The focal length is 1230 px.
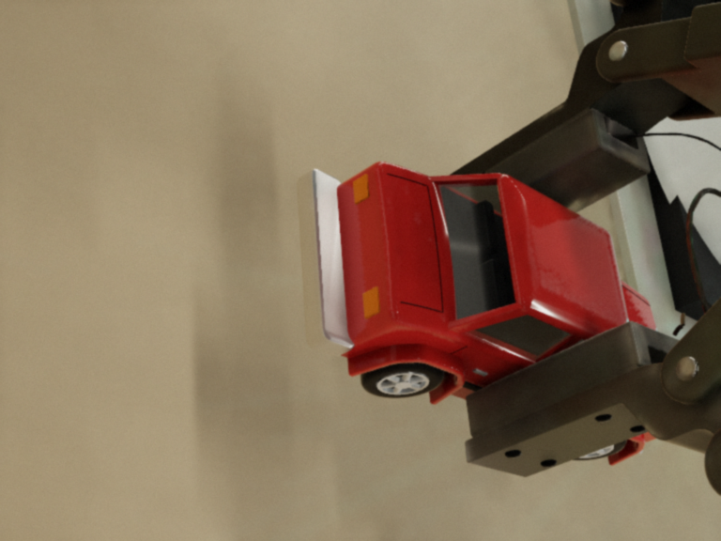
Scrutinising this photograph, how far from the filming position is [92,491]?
27.1cm

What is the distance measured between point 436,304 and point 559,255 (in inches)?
1.30

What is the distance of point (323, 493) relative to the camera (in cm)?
32.1

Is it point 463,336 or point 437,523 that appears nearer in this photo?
point 463,336

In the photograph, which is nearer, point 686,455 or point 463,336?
point 463,336

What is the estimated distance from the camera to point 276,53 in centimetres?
38.3

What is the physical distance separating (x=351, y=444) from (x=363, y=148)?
106 mm

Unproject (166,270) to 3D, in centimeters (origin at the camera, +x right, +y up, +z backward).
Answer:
(-5.0, 0.0, -31.3)

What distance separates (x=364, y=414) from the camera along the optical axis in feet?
1.130

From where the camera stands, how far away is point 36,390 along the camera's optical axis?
0.271m

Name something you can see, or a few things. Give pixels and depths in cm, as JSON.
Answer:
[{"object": "red toy car", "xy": [417, 305], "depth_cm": 24.6}]

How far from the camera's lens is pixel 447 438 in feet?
1.203

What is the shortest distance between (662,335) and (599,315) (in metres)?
0.020

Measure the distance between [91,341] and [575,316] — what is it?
11.2cm

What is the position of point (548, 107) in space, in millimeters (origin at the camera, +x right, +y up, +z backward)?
(77, 66, -499)

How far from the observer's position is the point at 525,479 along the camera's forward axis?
1.266 ft

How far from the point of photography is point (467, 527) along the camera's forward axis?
1.171 ft
